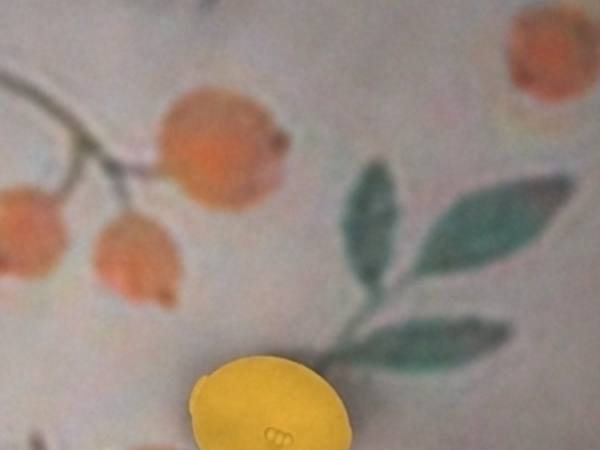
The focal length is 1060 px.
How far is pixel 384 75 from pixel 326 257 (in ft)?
0.15

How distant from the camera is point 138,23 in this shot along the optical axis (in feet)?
0.81

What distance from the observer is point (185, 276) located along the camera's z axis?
0.830 ft

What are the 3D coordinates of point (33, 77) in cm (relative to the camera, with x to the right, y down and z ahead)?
(-6.2, -3.4, 24.7)

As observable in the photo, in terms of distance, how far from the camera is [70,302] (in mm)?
252

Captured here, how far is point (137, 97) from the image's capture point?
24.9 centimetres

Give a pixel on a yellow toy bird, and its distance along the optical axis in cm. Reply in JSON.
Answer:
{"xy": [263, 416], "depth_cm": 22.3}

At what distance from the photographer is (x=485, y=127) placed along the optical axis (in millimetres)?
254

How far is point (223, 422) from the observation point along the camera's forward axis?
0.23m

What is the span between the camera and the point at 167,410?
0.26 metres

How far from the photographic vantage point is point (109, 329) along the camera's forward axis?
0.25 metres

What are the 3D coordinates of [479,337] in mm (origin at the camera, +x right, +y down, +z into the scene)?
(44, 27, 259)
